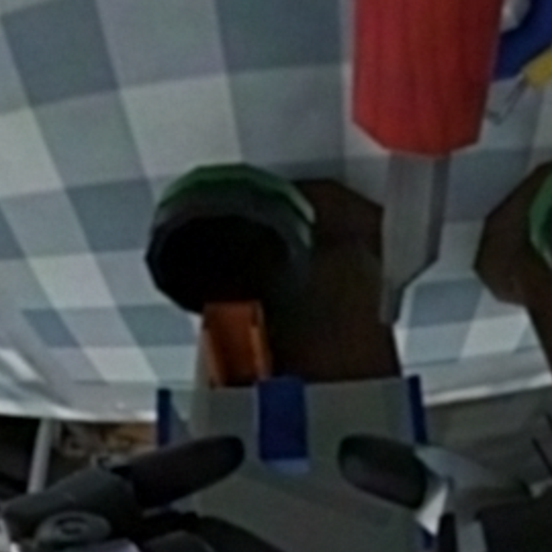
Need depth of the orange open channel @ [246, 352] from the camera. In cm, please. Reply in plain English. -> The orange open channel @ [246, 352] has a depth from the camera of 19.3 cm.
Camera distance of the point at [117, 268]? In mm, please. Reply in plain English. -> Looking through the camera, the point at [117, 268] is about 304 mm away.
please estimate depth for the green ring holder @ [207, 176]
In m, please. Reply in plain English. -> Looking through the camera, the green ring holder @ [207, 176] is about 0.165 m away.
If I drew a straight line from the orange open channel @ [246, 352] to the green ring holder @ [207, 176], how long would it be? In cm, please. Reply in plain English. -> Going straight from the orange open channel @ [246, 352] to the green ring holder @ [207, 176] covers 7.4 cm.
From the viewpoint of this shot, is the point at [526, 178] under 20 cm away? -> Nope.
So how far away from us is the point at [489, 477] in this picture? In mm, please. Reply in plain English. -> In this image, the depth of the point at [489, 477] is roughly 91 mm.
